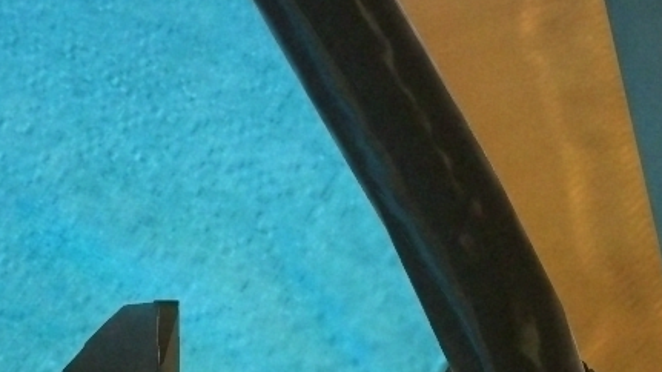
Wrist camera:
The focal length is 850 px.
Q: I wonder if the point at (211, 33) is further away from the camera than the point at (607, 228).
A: no
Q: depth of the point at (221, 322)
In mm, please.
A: The distance from the camera to the point at (221, 322) is 300 mm.
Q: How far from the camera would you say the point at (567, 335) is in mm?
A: Seen from the camera, the point at (567, 335) lies at a depth of 45 mm.
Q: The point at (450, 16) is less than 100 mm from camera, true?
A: no
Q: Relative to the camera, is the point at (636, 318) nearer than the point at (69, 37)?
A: no
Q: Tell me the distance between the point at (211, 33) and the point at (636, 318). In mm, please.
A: The direct distance between the point at (211, 33) and the point at (636, 318) works out to 203 mm.
